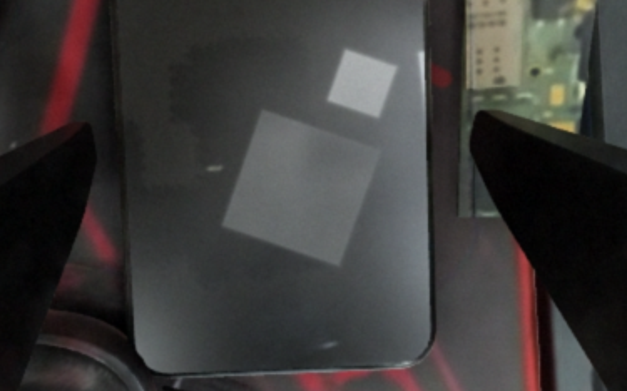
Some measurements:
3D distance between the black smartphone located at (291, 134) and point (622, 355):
7.0 cm
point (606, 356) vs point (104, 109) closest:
Point (606, 356)
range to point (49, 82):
11.1 cm
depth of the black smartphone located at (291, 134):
11.7 cm
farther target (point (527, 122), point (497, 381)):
Point (497, 381)
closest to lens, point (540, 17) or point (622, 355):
Point (622, 355)
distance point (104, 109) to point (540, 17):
11.3 cm
